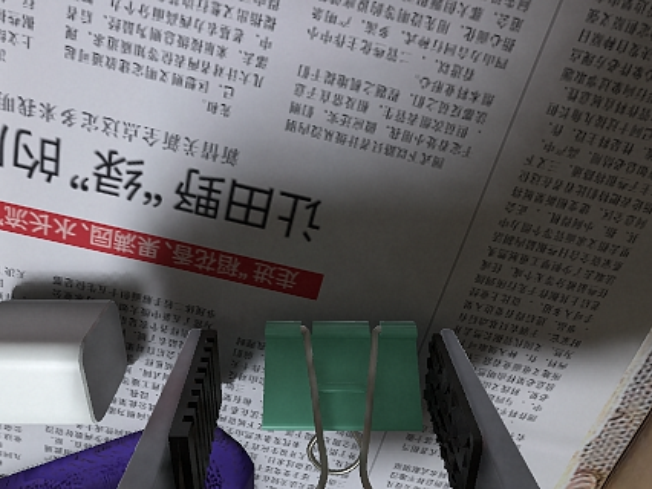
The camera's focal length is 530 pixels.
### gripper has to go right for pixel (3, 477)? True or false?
False.

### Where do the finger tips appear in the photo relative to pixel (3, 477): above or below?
The finger tips appear above pixel (3, 477) in the photo.

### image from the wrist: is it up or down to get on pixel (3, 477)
Needs to go down.

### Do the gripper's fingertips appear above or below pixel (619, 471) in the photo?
The gripper's fingertips appear above pixel (619, 471) in the photo.

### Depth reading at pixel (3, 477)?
Somewhere near 6.7 inches.

